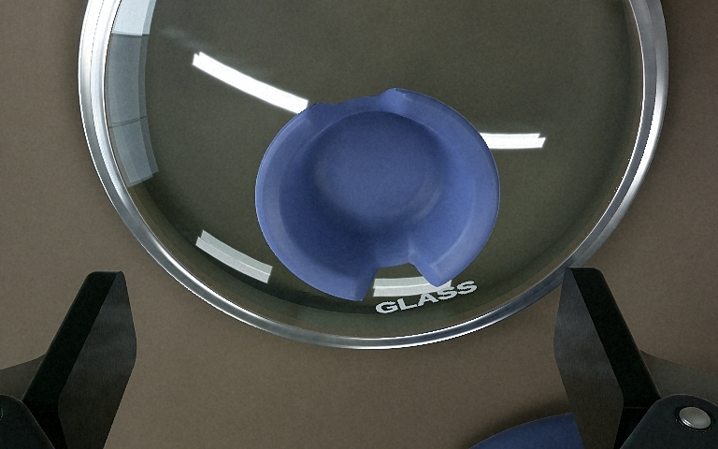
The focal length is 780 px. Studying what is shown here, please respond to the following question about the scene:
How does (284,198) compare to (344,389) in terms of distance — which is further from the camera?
(344,389)

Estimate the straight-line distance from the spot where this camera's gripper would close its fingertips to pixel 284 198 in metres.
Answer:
0.037

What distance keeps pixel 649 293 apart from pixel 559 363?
14.4 cm

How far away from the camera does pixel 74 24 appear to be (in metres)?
0.230

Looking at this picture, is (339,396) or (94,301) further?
(339,396)

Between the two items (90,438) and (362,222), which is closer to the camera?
(90,438)

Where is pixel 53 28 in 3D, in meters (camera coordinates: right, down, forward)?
(-0.090, -0.058, 0.231)

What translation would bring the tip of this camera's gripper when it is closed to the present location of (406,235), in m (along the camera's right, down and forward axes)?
(0.016, -0.007, 0.049)

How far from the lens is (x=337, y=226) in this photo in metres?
0.214

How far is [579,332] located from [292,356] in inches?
6.77

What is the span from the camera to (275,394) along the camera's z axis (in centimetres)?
30.6

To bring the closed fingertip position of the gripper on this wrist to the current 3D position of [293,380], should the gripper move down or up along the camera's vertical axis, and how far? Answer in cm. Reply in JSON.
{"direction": "down", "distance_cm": 5.0}

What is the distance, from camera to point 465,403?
0.309 metres

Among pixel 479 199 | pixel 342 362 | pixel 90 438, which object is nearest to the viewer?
pixel 90 438

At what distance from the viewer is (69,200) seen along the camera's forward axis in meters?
0.261

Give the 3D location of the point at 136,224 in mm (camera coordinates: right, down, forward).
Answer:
(-71, 0, 250)

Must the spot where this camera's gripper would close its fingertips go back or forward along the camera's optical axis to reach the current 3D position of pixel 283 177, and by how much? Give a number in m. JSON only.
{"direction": "forward", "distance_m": 0.025}

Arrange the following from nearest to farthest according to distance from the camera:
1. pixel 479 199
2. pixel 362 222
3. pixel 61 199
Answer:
pixel 479 199, pixel 362 222, pixel 61 199

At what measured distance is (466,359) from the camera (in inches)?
11.70

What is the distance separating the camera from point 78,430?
0.411ft

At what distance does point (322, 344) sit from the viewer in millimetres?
277

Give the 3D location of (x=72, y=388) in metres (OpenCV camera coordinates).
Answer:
(-0.045, 0.026, 0.123)

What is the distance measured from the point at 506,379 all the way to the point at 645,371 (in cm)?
18.6

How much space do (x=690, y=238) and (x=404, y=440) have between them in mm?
136

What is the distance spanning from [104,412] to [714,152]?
8.08 inches

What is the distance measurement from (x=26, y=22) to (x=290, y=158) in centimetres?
10.2

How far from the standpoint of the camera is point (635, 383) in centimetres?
11.9
